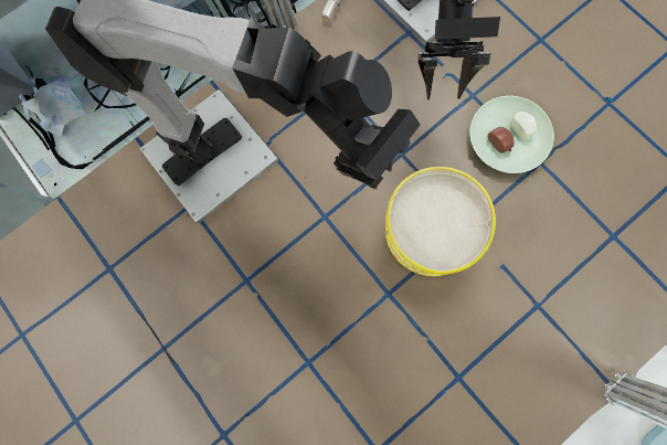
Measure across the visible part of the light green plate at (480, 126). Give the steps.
Real size ≈ 19.6 cm
Opposite edges: (470, 134), (554, 134)
Apparent size = 554 - 470 = 84 px
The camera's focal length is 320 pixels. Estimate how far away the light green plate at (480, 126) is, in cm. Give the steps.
Depth = focal length * real size / apparent size = 320 * 19.6 / 84 = 74.7 cm
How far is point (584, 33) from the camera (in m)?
0.84
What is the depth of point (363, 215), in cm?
78.4
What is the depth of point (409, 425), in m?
0.71
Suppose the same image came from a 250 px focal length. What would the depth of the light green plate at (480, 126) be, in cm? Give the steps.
Depth = focal length * real size / apparent size = 250 * 19.6 / 84 = 58.3 cm
